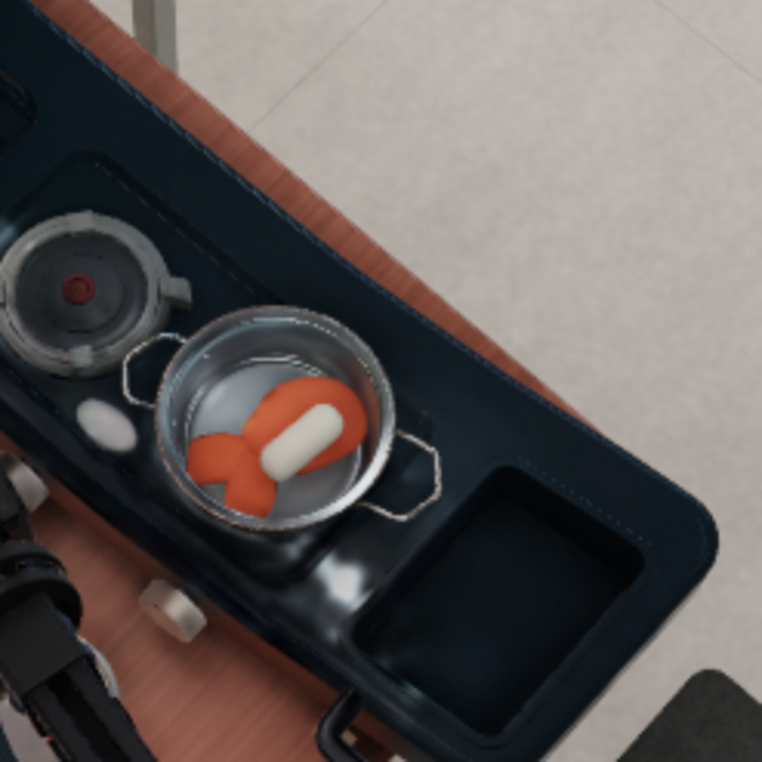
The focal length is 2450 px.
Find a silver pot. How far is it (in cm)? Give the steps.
Position in the image: (248, 347)
Opposite edges: (182, 491), (380, 364)
Span in the image = √((380 − 182)² + (491 − 364)²) = 235 px
Real span ≈ 9.8 cm
Distance = focal length × real span ÷ span in the image = 2450 × 9.8 ÷ 235 = 102.2 cm
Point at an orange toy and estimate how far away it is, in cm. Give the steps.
Position in the image: (288, 427)
Opposite edges: (221, 484), (348, 388)
Span in the image = √((348 − 221)² + (484 − 388)²) = 159 px
Real span ≈ 6.7 cm
Distance = focal length × real span ÷ span in the image = 2450 × 6.7 ÷ 159 = 103.2 cm
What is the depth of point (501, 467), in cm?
103.8
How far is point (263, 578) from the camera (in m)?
1.022
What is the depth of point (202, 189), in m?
1.086
